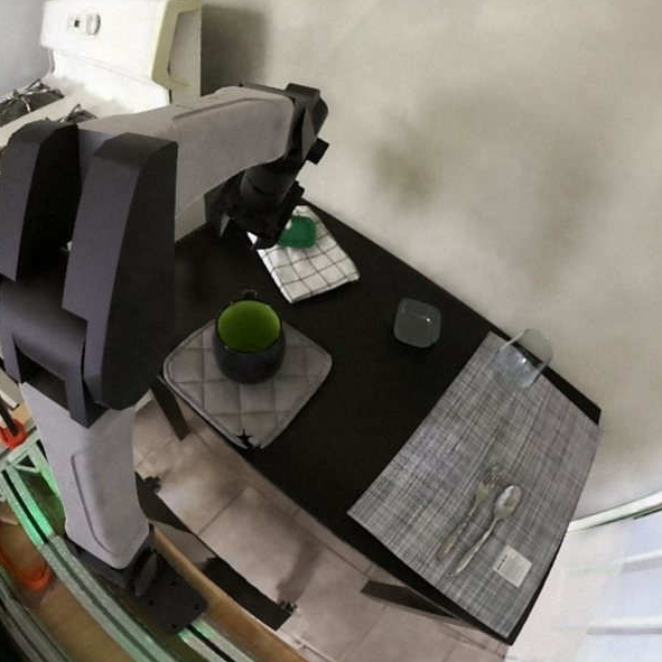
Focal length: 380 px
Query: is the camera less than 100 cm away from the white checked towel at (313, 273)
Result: Yes.
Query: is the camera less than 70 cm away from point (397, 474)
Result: Yes.
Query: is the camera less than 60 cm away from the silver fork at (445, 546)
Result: Yes.
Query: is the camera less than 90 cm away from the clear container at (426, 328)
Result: Yes.
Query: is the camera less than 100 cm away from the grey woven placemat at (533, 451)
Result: Yes.
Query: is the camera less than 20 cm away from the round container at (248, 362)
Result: No.
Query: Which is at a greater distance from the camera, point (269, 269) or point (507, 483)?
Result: Point (269, 269).
